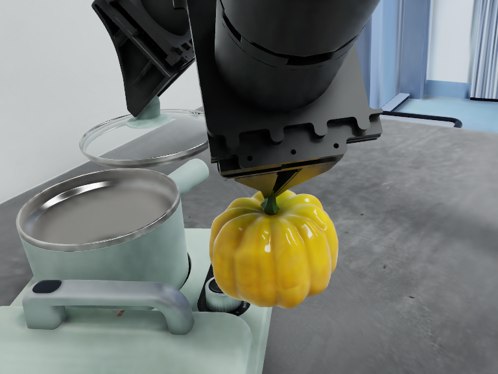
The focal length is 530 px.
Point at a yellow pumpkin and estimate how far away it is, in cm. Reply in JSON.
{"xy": [279, 235], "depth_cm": 30.5}
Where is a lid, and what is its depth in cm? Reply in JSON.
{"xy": [152, 137], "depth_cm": 55.2}
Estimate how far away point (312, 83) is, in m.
0.21
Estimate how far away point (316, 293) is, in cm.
32.5
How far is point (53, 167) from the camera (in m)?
0.94
